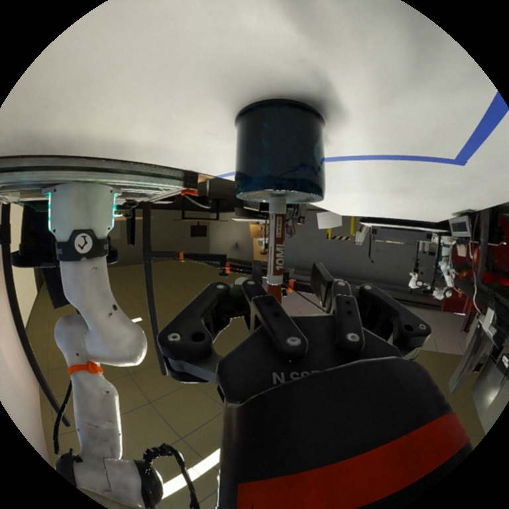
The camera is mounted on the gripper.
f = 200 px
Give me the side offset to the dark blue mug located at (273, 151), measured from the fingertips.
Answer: 1.1cm left
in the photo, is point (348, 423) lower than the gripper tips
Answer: yes
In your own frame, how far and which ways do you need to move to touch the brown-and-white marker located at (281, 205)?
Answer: 0.0cm left / 5.0cm up / 4.9cm forward
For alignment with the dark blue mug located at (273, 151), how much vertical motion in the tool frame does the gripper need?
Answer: 10.2cm up
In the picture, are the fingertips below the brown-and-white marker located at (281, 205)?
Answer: yes
